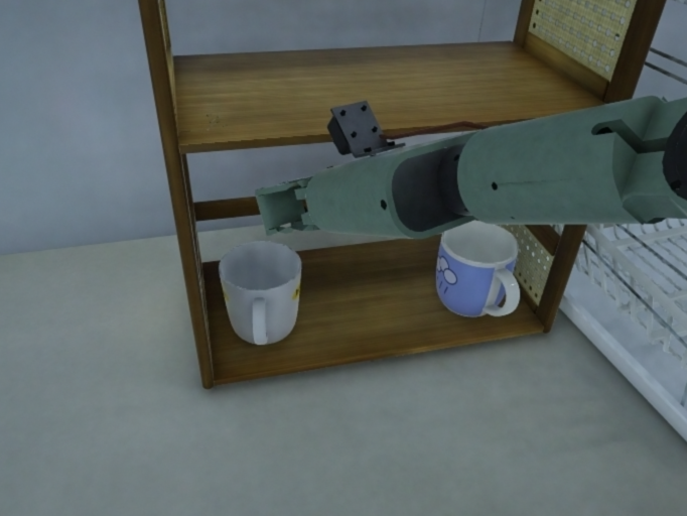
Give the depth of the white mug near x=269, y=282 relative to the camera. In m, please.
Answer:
0.659m
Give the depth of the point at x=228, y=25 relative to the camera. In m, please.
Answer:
0.666m
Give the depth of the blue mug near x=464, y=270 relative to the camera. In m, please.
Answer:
0.627m
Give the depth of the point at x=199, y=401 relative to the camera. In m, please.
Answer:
0.583m
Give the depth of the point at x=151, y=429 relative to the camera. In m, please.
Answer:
0.554m
